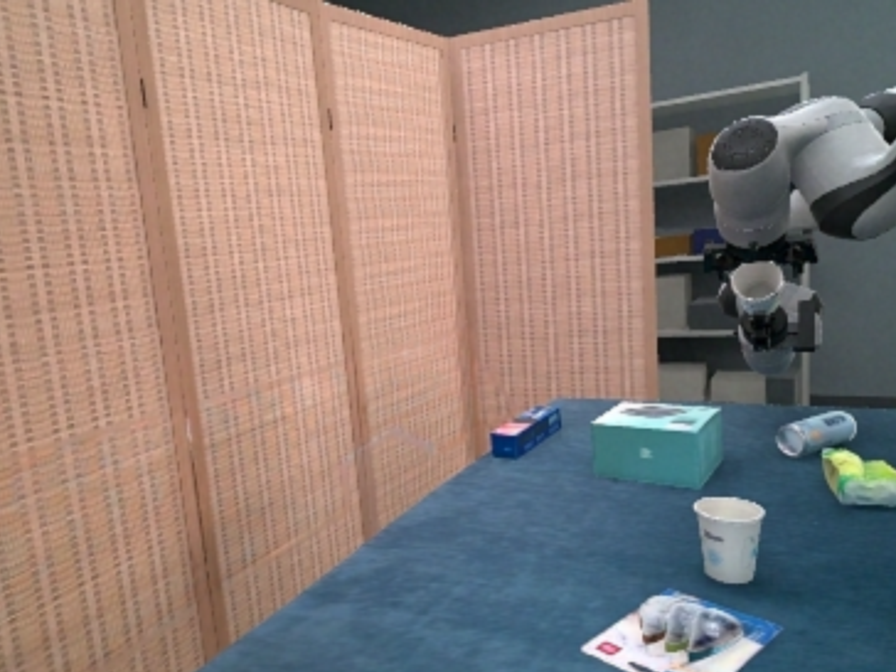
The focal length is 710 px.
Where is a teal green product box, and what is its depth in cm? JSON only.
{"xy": [668, 434], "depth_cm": 111.9}
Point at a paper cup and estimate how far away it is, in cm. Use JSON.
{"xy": [722, 550], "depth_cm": 80.7}
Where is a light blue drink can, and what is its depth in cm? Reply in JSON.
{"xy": [816, 434], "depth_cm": 118.9}
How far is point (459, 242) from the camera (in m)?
1.961
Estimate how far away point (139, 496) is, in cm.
114.0
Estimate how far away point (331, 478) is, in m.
1.563
